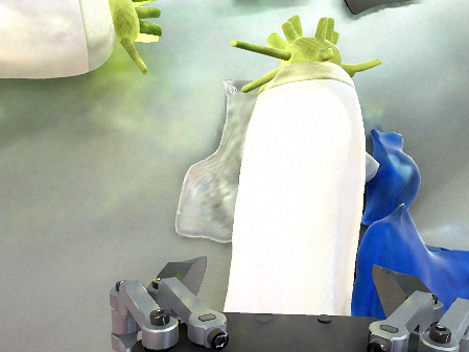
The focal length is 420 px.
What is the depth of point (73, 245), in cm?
23.4
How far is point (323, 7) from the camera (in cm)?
36.1
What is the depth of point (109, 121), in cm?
25.9
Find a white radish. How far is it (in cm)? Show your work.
Location: (326, 153)
Edge pixels: (242, 163), (364, 166)
Size in pixels = sqrt((364 - 242)^2 + (166 - 163)^2) = 122 px
Actual size: about 6.7 cm
Depth = focal length * actual size / size in pixels = 420 * 6.7 / 122 = 23.1 cm
